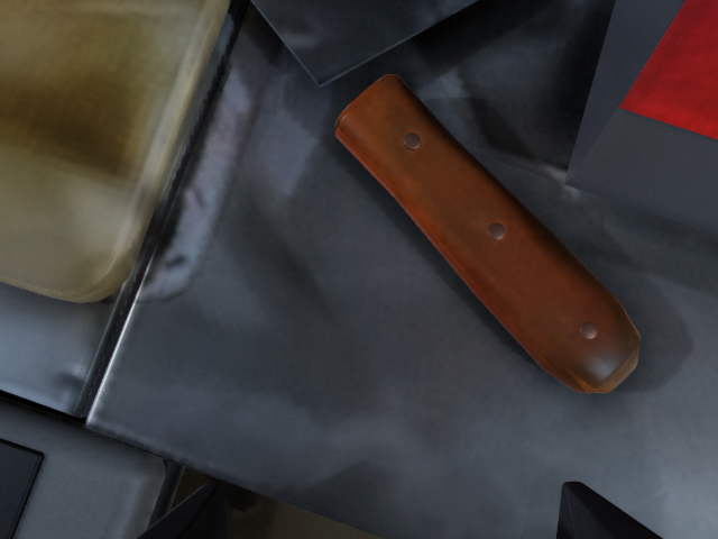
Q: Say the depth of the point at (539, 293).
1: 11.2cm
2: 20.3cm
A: 2
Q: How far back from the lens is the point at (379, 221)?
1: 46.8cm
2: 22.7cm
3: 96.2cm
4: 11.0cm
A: 2
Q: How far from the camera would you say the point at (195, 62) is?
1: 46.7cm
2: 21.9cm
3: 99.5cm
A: 2
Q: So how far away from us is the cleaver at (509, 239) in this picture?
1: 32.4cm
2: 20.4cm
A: 2
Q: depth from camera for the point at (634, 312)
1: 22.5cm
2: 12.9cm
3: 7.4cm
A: 1
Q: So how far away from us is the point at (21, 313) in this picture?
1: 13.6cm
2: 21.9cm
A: 2
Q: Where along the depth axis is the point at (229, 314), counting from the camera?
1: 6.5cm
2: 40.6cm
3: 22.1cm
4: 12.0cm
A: 3
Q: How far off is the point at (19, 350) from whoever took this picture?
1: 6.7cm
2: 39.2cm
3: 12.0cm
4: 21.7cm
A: 4
